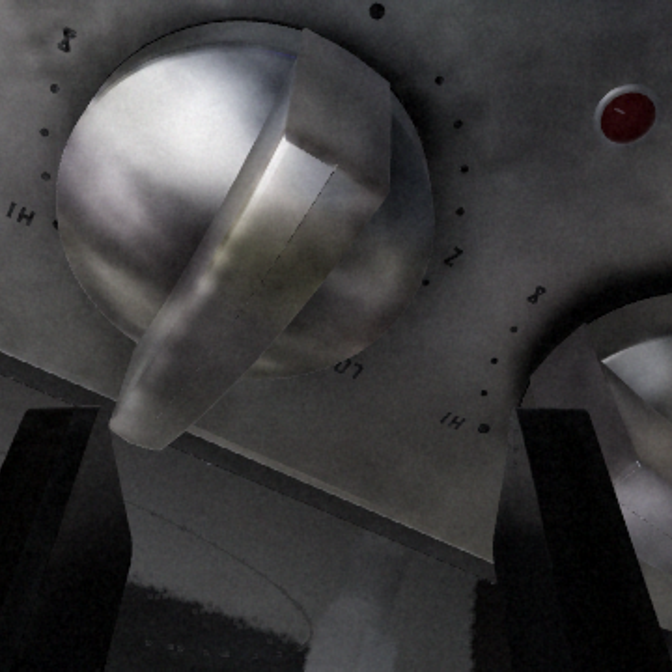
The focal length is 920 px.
Query: From this photo, how wide is the stove knob at (221, 224)? Round it.
Result: Probably around 5 cm.
Query: i need the depth for the stove knob at (221, 224)
Round it.
Result: It's about 11 cm away.
